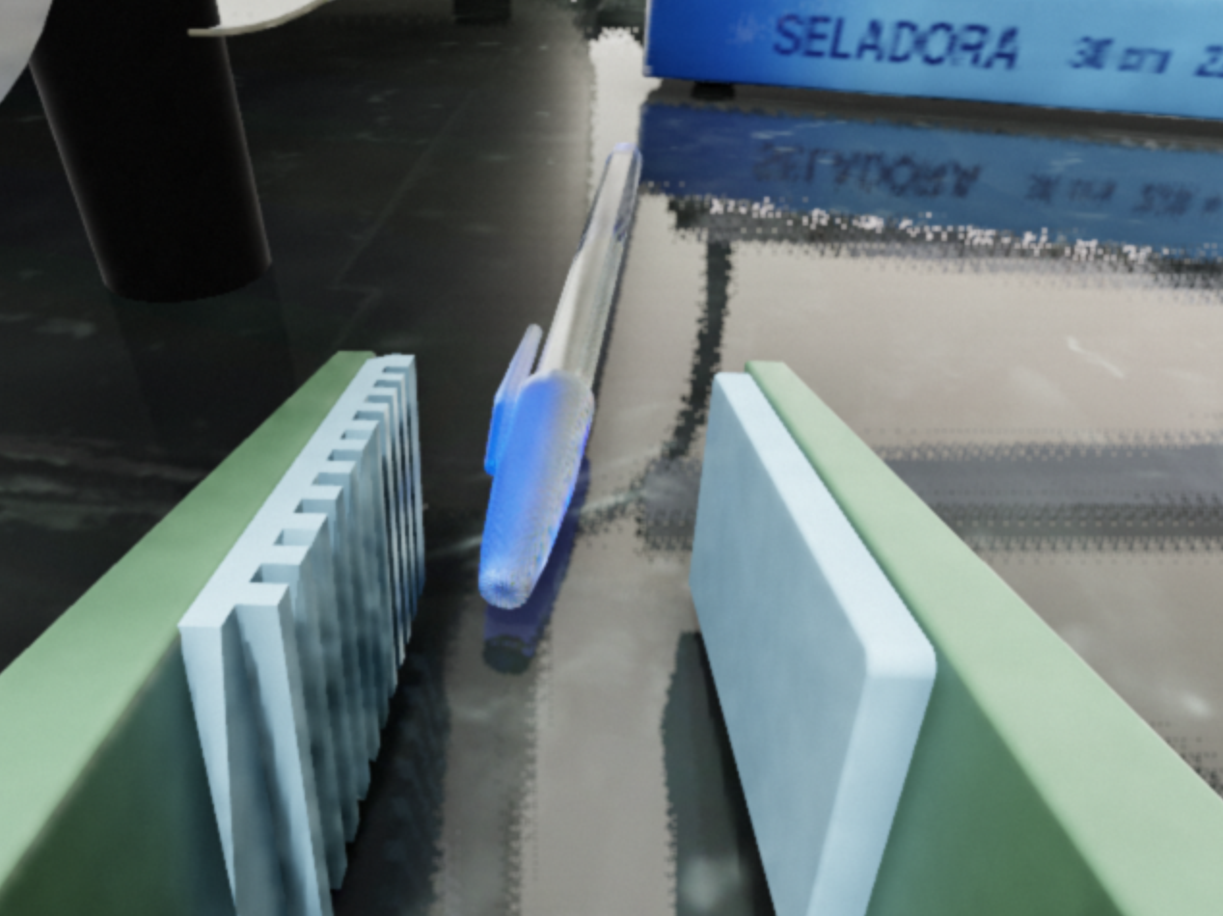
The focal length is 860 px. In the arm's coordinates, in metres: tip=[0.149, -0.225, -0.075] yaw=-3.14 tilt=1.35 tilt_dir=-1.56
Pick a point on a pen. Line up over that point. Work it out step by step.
Pen: pixel (579, 330)
Going straight down, the gripper lands at: (553, 588)
Gap right in the image ≈ 0.003 m
Gap up in the image ≈ 0.044 m
Image right, in the arm's axes = (cos(yaw), sin(yaw)) = (cos(-3.14), sin(-3.14)) = (-1.000, -0.002)
Image up, in the arm's axes = (-sin(yaw), cos(yaw)) = (0.002, -1.000)
Move = gap right * image right + gap up * image up = 0.003 * (-1.000, -0.002) + 0.044 * (0.002, -1.000) = (-0.003, -0.044) m
New position = tip + move = (0.149, -0.225) + (-0.003, -0.044) = (0.146, -0.269) m
Distance to move = sqrt((-0.003)^2 + (-0.044)^2) = 0.044 m
Lined up before the move (within 0.02 m)? 0.044 >= 0.02, so no
